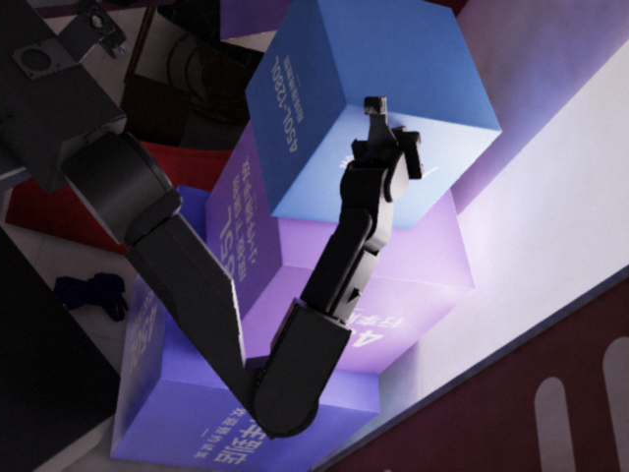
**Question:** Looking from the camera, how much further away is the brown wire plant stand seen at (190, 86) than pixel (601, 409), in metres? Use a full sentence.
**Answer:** Taking pixel (601, 409) as the reference, the brown wire plant stand seen at (190, 86) is farther away by 1.52 m.

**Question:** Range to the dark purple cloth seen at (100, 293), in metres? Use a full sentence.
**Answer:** The dark purple cloth seen at (100, 293) lies at roughly 2.15 m from the camera.

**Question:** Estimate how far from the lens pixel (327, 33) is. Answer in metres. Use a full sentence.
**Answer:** As far as I can tell, pixel (327, 33) is 1.26 m from the camera.

